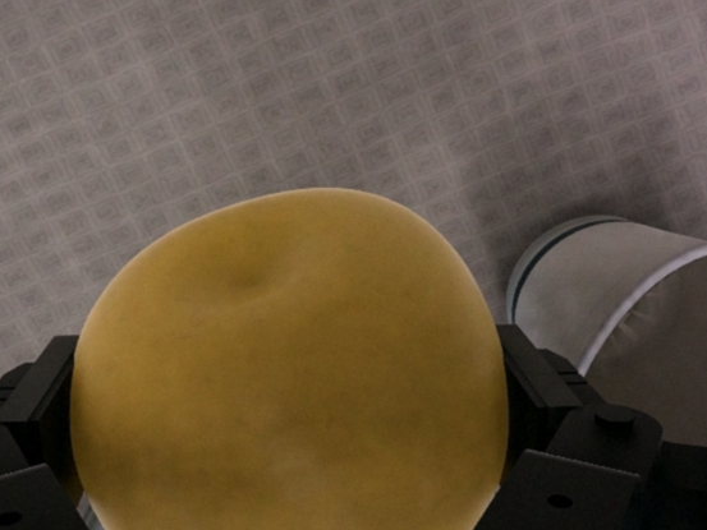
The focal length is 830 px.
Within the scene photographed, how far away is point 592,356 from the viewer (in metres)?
0.17

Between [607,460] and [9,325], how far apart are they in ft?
0.67

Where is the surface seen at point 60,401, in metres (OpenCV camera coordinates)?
(-0.044, 0.021, 0.124)

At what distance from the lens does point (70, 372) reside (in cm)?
13.0

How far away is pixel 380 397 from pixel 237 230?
1.64 inches

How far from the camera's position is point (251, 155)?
243mm

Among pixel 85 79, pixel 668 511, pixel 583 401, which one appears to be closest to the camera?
pixel 668 511

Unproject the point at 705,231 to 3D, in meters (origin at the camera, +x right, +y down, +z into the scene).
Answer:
(0.107, -0.010, 0.260)

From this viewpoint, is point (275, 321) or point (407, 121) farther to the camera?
point (407, 121)

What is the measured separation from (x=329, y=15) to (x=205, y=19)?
35 mm

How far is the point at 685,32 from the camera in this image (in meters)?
0.24

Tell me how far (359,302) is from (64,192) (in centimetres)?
15.5

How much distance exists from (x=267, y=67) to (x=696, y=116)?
0.414 feet

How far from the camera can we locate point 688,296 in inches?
9.95

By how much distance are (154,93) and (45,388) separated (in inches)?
5.21

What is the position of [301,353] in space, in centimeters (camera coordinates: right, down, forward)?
(-0.7, 1.2, 11.2)

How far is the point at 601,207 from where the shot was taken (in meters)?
0.26

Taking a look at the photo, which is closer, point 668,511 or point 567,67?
point 668,511

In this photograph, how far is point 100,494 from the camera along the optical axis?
0.12 meters

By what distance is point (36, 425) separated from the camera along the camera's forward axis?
113 millimetres

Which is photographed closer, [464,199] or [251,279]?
[251,279]

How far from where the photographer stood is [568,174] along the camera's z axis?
25.2 cm

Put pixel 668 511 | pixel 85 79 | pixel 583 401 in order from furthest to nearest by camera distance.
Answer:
pixel 85 79
pixel 583 401
pixel 668 511
